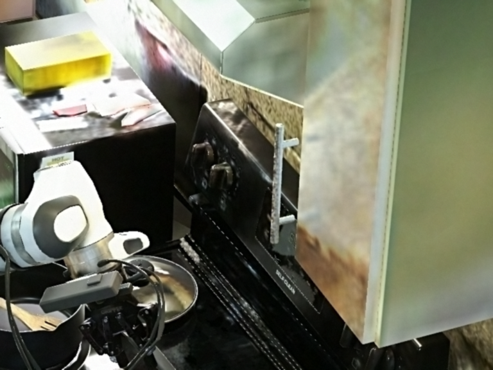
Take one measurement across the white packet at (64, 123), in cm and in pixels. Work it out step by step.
Actual span ~ 7.4 cm
Edges: (39, 126), (80, 122)
Span in pixels = sqrt((80 - 39)**2 + (126 - 122)**2) = 41 px
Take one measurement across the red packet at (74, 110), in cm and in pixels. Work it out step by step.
Actual span ~ 5.7 cm
Edges: (56, 114), (87, 108)
Span in pixels = sqrt((87 - 56)**2 + (114 - 108)**2) = 32 px
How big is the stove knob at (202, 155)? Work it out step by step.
Actual span ~ 4.7 cm
Edges: (201, 168), (204, 142)
Span in pixels = sqrt((204 - 201)**2 + (168 - 142)**2) = 26 px
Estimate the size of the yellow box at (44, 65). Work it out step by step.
Actual span ~ 19.3 cm
Edges: (6, 73), (109, 52)
Span in pixels = sqrt((109 - 6)**2 + (73 - 52)**2) = 105 px
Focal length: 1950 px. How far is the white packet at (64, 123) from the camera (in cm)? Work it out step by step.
Distance = focal length * actual span / span in pixels = 1950 * 7.4 / 41 = 352.0 cm
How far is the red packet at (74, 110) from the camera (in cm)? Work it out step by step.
Distance = focal length * actual span / span in pixels = 1950 * 5.7 / 32 = 347.3 cm
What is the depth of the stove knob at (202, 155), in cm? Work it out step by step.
Distance = focal length * actual span / span in pixels = 1950 * 4.7 / 26 = 352.5 cm
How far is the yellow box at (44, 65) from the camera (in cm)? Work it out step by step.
Distance = focal length * actual span / span in pixels = 1950 * 19.3 / 105 = 358.4 cm
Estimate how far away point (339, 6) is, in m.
2.333
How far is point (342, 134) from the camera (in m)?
2.403
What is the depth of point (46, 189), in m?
2.930
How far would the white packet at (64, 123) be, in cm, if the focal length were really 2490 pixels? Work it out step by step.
Distance = focal length * actual span / span in pixels = 2490 * 7.4 / 41 = 449.4 cm
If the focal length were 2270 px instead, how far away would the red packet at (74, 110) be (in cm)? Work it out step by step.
Distance = focal length * actual span / span in pixels = 2270 * 5.7 / 32 = 404.3 cm
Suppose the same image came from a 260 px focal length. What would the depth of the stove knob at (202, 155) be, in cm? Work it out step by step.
Distance = focal length * actual span / span in pixels = 260 * 4.7 / 26 = 47.0 cm
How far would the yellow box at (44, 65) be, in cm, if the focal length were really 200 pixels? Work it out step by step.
Distance = focal length * actual span / span in pixels = 200 * 19.3 / 105 = 36.8 cm
